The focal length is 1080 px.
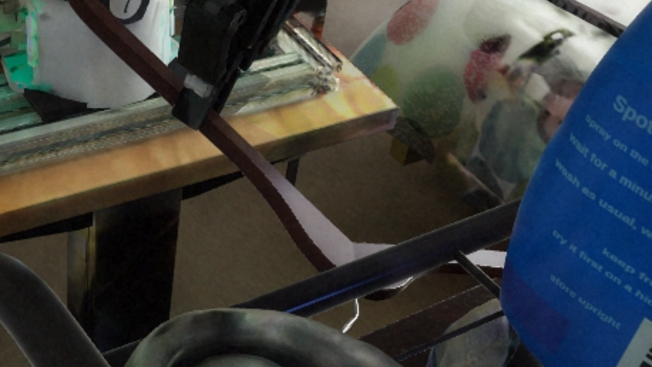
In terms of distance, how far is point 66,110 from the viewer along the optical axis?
1.027m

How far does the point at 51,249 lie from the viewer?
197.0cm

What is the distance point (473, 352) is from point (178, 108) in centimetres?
26.4

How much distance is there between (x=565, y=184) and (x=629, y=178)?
2.4 cm

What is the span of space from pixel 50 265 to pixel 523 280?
166.1 cm

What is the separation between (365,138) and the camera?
2.416 m

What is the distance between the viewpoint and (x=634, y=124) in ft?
1.096

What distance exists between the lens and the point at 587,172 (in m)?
0.352

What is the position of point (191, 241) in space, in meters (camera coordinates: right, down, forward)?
(-0.258, 0.110, 2.055)

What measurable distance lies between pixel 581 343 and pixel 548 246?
0.111 feet

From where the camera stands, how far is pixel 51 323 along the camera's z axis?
0.234m

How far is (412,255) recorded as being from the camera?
418mm

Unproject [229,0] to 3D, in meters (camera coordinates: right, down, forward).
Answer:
(-0.053, -0.100, 0.597)

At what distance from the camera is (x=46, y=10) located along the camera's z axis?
0.999 metres
